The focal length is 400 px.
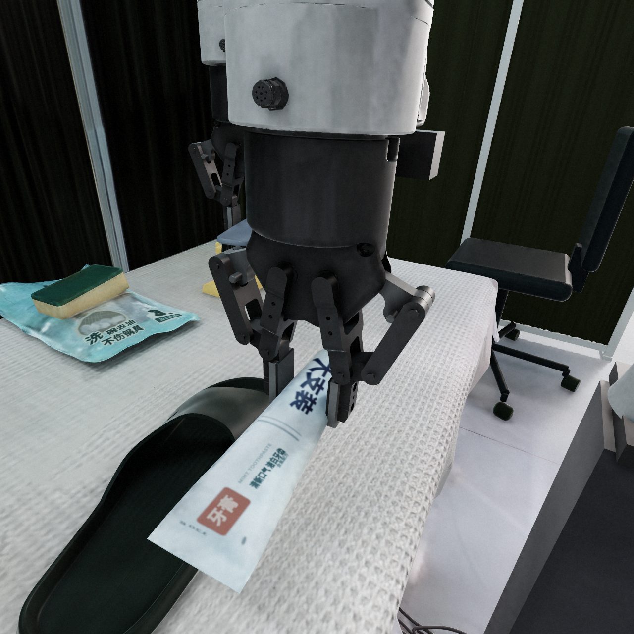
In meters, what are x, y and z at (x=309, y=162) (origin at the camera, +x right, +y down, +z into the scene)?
(-0.003, -0.064, 0.166)

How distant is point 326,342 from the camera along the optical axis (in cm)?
22.3

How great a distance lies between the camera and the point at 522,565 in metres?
0.63

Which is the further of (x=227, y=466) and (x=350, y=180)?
(x=227, y=466)

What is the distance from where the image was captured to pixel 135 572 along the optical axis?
0.27m

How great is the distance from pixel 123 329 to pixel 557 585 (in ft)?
2.08

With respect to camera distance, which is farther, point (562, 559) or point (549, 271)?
point (549, 271)

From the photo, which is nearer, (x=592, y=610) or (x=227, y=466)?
(x=227, y=466)

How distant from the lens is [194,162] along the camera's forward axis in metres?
0.44

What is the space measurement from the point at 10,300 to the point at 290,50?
0.63m

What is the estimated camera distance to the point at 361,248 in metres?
0.20

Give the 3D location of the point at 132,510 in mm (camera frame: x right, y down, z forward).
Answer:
(-141, 149, 309)

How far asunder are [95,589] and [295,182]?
0.913 feet

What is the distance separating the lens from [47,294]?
541 millimetres

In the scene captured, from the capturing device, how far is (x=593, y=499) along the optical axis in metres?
0.43

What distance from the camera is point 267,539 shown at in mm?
191

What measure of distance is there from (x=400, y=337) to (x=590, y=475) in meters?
0.36
